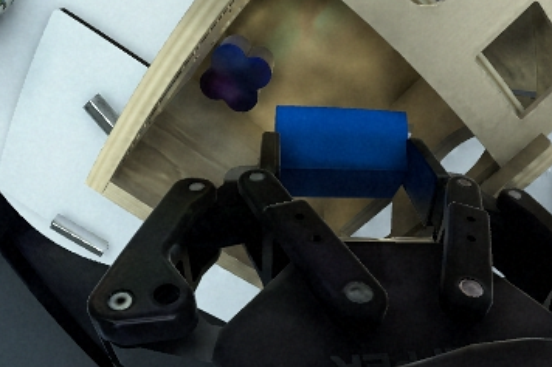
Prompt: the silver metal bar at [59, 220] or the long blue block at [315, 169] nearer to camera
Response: long blue block

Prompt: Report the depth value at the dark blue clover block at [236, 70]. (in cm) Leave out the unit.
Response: 22

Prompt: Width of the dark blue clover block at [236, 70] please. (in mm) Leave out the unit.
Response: 37

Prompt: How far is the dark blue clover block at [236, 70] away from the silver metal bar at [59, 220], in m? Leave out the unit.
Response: 0.23

